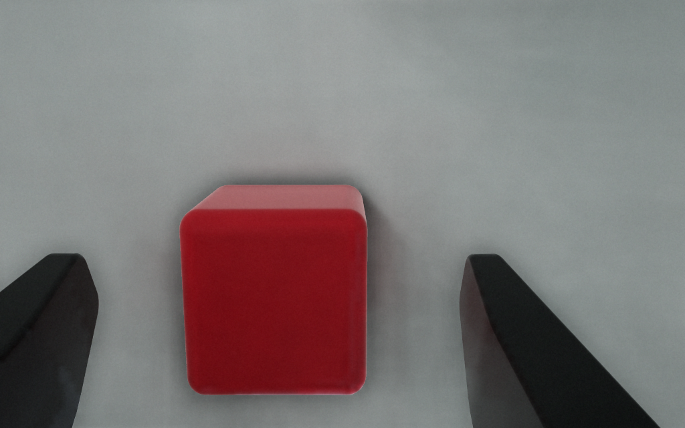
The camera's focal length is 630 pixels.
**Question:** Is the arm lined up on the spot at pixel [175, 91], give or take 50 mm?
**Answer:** yes

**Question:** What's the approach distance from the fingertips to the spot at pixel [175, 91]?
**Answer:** 32 mm

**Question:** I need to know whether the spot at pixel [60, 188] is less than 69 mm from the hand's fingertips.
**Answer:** yes

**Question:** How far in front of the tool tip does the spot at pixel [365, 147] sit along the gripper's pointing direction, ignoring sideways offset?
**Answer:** 27 mm

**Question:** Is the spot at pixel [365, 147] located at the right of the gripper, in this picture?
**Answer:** yes

